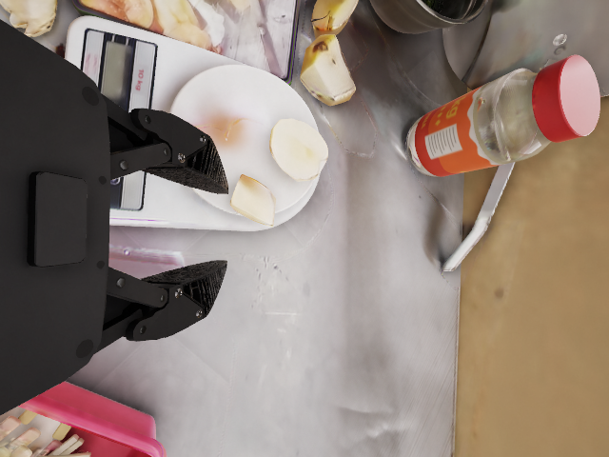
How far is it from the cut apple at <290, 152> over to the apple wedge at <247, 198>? The vector from the cut apple at <290, 152> to the apple wedge at <247, 198> has a length of 0.060 m.
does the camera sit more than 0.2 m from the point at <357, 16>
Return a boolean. true
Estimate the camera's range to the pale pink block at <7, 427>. Judging by eye, the pale pink block at <7, 427> is 0.206 m from the camera.
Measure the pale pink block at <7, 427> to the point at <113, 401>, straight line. Going straight from the pale pink block at <7, 427> to the point at <113, 401> covers 0.066 m.
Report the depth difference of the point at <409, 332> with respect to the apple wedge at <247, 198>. The distance from the camera to the point at <409, 332> exceeds that to the apple wedge at <247, 198> by 0.139 m.
